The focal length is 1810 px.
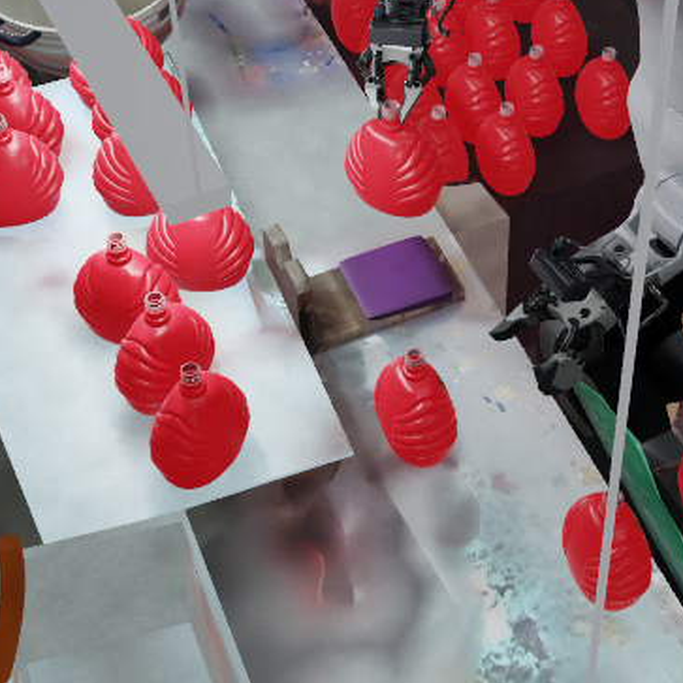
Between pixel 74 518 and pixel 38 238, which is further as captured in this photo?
pixel 38 238

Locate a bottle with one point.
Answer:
(503, 145)

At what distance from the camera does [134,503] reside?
2099 millimetres

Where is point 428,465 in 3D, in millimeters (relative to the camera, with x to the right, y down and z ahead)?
(107, 154, 2236)

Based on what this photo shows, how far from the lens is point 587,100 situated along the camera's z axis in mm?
3130

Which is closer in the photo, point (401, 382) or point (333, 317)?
point (401, 382)

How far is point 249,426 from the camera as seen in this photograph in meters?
2.168

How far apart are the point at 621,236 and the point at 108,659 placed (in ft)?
2.496

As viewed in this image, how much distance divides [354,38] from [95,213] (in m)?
1.023

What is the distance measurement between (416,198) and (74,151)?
511mm

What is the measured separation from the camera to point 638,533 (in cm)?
204.0

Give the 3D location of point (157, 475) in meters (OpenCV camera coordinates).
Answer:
(-0.216, 0.157, 2.125)

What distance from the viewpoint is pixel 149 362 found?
210.7 cm

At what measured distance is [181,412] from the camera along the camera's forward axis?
202.8cm

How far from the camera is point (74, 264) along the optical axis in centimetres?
236.1

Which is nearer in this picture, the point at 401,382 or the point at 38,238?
the point at 401,382

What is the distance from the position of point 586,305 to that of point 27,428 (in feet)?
2.261

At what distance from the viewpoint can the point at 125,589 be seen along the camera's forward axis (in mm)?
2066
